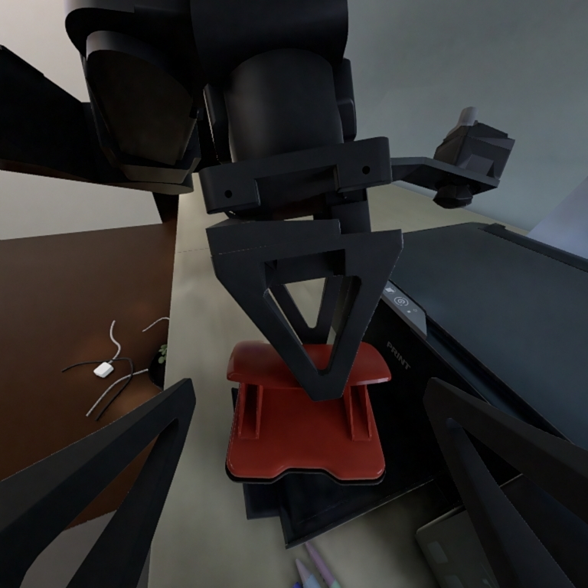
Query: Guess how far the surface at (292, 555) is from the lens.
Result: 21.7 cm.
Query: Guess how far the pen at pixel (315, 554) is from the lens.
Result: 21.3 cm.
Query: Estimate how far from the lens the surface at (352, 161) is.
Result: 7.4 cm.
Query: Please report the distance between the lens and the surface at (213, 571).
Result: 20.9 cm.
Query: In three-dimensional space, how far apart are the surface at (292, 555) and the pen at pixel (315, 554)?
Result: 2.3 cm.
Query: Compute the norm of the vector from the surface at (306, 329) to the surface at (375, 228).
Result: 79.5 cm.
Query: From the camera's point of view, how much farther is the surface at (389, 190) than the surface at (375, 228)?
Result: 45.0 cm.
